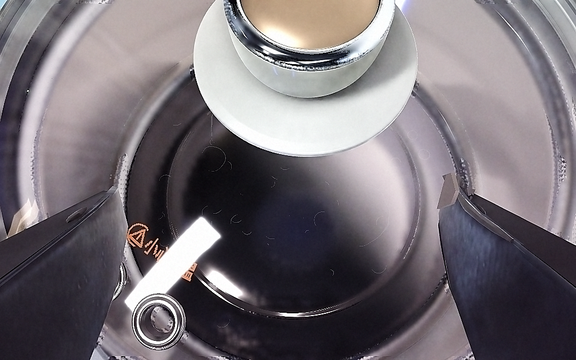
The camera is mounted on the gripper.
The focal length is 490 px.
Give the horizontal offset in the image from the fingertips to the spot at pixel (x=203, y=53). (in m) 0.024 m left.
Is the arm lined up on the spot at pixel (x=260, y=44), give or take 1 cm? No.
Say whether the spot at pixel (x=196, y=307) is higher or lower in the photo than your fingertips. Lower.
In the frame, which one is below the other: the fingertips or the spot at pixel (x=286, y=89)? The fingertips.
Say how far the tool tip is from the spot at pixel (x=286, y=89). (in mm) 45 mm.
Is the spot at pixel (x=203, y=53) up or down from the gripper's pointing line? Up.
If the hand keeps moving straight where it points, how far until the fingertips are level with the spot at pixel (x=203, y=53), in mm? 65 mm.
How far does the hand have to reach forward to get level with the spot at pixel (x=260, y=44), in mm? 37 mm.
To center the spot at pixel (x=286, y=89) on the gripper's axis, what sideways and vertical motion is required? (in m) 0.001 m right / 0.011 m up.
